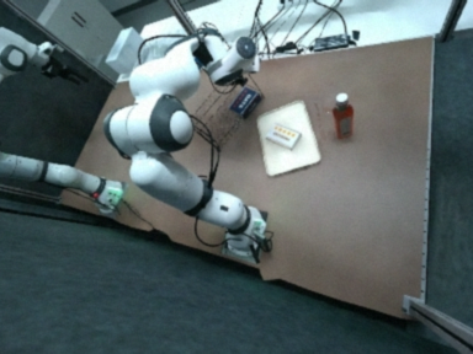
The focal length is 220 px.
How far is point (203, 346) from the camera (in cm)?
31.2
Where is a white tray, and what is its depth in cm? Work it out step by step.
Location: (272, 160)
Opposite edges: (261, 145), (312, 130)
Size in pixels = √((312 − 261)² + (145 − 130)²) = 53 px
Physical size ≈ 26.6 cm
Depth = focal length × physical size / size in pixels = 220 × 26.6 / 53 = 110.4 cm
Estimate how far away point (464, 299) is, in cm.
68.5
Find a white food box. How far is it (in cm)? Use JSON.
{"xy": [277, 132], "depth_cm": 108.9}
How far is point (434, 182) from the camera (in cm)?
82.3
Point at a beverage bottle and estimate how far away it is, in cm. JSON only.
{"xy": [341, 122], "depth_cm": 86.2}
